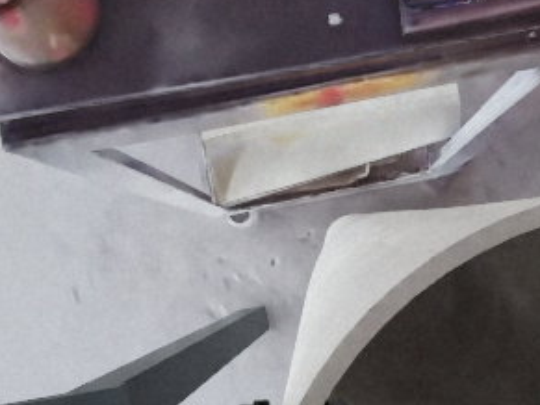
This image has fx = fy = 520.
Q1. is the point at (507,396) further away than 16 centimetres from cam
(Y/N)
A1. Y

Q2. The point at (305,17) — depth? A rough figure will do. Spell it out.
A2. thirty-six centimetres

Q3. please estimate depth for the point at (399,162)
A rough figure will do. Spell it out.
A3. one hundred nine centimetres

